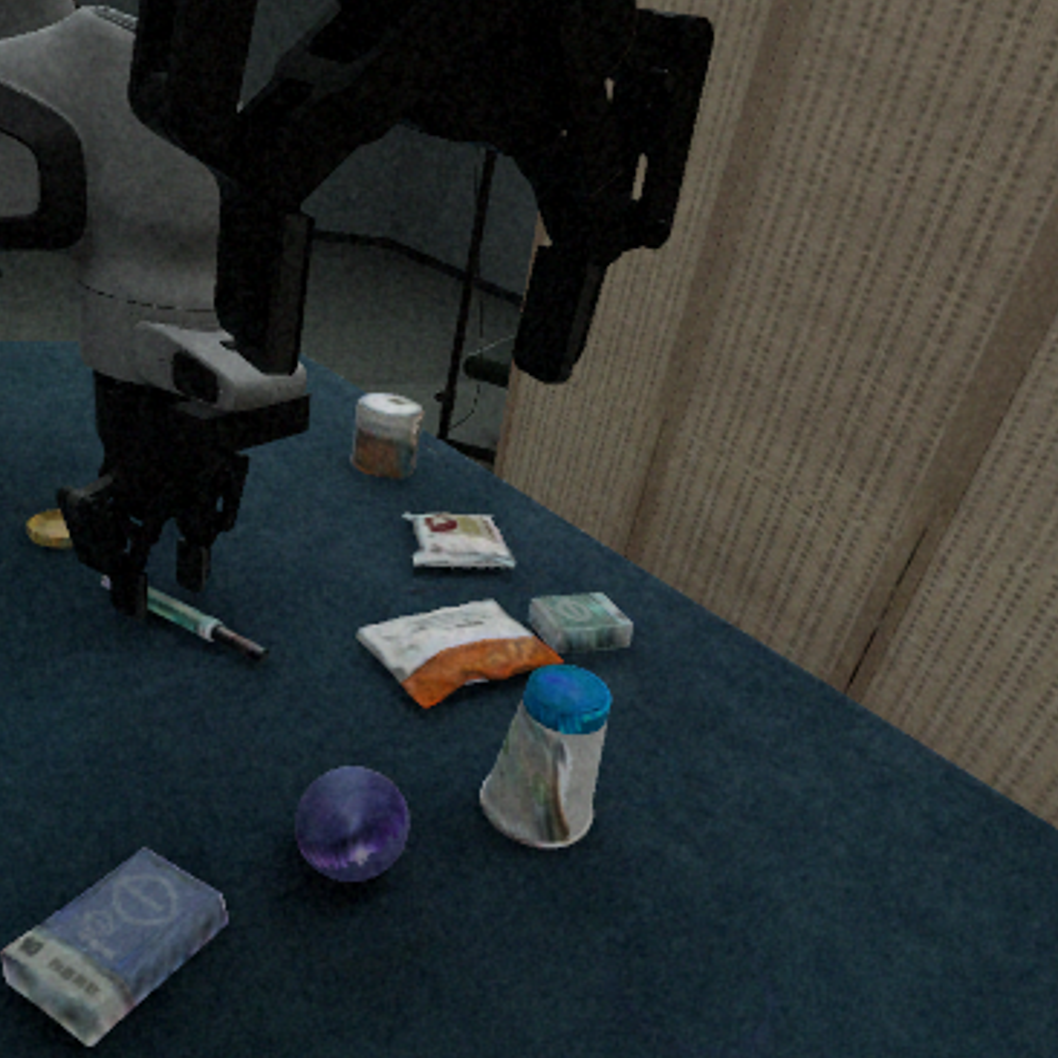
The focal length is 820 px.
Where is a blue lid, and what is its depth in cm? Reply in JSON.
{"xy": [556, 698], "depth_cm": 45.5}
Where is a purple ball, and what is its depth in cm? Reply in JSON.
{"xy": [351, 805], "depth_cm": 40.7}
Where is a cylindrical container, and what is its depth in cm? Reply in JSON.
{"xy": [385, 452], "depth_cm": 87.8}
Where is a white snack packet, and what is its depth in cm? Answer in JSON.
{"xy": [437, 536], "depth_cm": 75.1}
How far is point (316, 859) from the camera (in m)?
0.407
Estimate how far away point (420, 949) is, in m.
0.409
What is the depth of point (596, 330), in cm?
160.9
